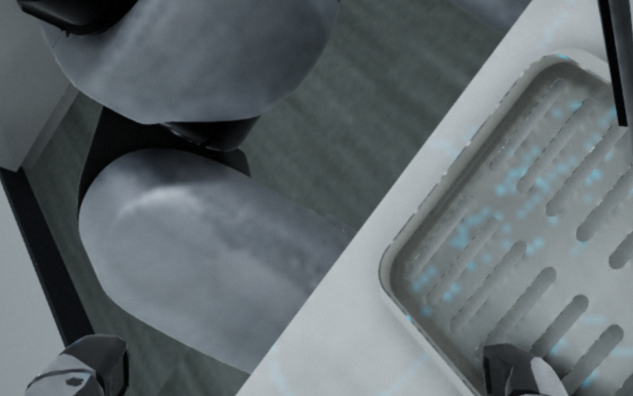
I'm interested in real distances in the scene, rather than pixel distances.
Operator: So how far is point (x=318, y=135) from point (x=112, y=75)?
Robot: 1030mm
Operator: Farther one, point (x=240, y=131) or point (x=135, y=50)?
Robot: Point (x=240, y=131)
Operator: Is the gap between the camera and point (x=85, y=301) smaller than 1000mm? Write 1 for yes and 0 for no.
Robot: 0
